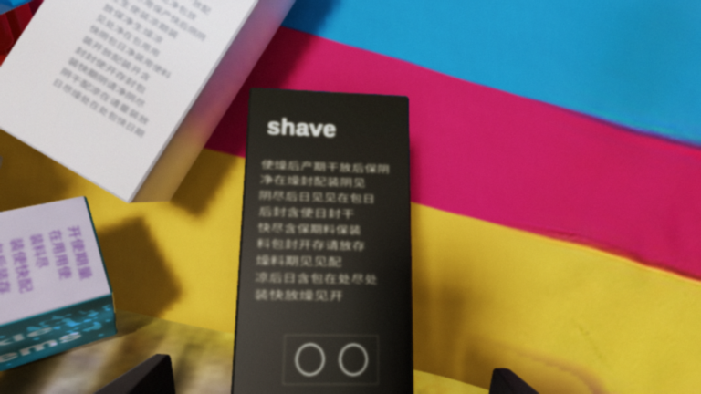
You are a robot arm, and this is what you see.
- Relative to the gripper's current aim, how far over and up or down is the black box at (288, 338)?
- left 0.4 inches and up 0.2 inches
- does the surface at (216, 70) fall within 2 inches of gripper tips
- no
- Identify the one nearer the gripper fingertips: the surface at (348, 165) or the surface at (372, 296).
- the surface at (372, 296)
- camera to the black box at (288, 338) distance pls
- about 4.3 inches
